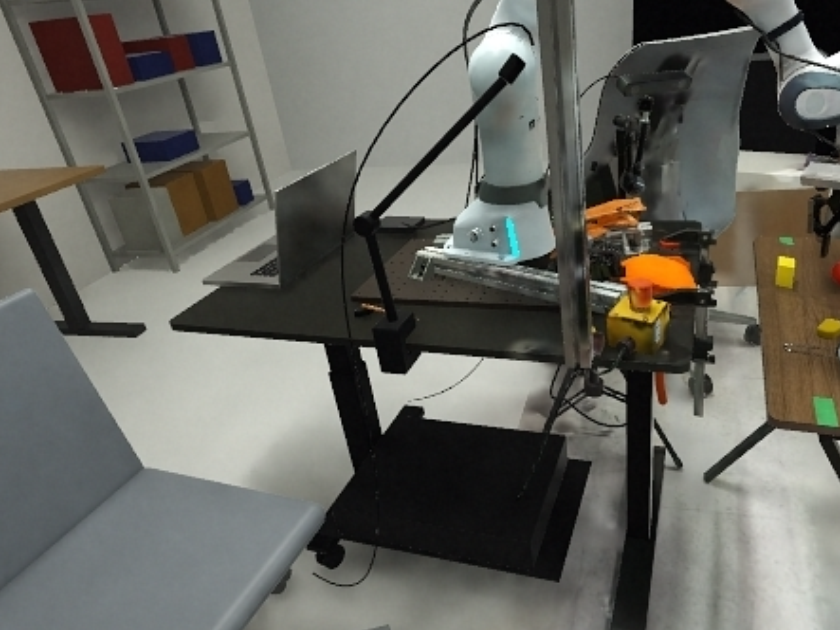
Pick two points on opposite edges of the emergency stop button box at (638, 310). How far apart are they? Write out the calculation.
Physical size ≈ 11.4 cm
Edge pixels: (638, 278), (638, 352)
Size in the image = 352 - 278 = 74 px
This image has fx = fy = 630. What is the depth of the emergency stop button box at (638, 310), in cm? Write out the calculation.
Distance = focal length * physical size / size in the image = 630 * 11.4 / 74 = 97.1 cm
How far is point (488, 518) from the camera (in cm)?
137.6
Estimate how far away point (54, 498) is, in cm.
110.2
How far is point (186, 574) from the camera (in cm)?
100.9
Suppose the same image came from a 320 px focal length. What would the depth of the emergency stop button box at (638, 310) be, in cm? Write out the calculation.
Distance = focal length * physical size / size in the image = 320 * 11.4 / 74 = 49.3 cm
